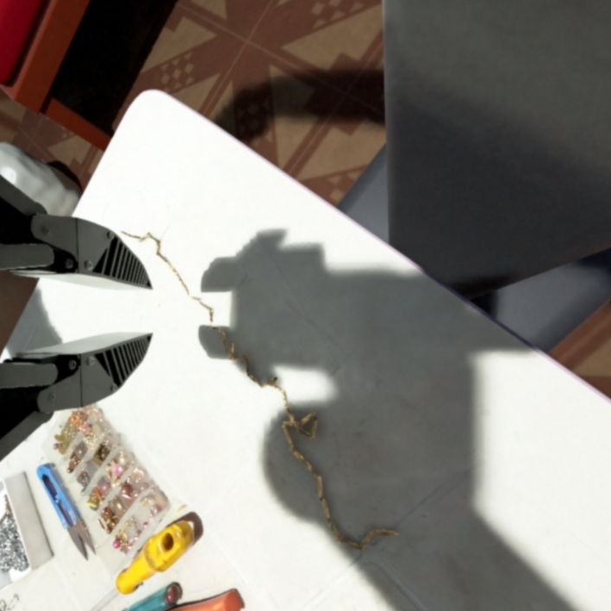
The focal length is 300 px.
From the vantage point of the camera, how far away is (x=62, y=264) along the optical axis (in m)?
0.104

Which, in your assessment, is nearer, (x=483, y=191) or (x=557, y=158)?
(x=557, y=158)

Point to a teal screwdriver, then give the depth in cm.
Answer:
[136, 610], 21.2 cm

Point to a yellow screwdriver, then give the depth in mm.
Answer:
[155,554], 199 mm

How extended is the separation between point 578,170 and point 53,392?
0.241 metres

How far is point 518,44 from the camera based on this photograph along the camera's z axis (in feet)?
0.430

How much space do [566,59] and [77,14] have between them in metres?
1.261

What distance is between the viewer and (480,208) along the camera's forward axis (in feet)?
0.818

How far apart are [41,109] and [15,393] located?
125.5 cm

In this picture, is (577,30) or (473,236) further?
(473,236)

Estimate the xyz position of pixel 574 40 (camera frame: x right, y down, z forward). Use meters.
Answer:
(0.083, -0.084, 0.120)

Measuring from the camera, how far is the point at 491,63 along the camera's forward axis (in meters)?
0.144

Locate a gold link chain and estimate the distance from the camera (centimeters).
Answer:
(301, 458), 20.2 centimeters

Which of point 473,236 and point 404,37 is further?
point 473,236

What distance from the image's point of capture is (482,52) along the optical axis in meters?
0.142

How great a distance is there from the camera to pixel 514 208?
0.222 meters

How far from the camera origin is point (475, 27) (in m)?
0.135

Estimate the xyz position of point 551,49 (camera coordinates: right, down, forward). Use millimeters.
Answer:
(81, -86, 126)

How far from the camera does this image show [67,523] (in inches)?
9.63

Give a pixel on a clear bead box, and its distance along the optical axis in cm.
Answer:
[157,506], 21.4 cm

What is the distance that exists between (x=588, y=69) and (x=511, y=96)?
0.030m
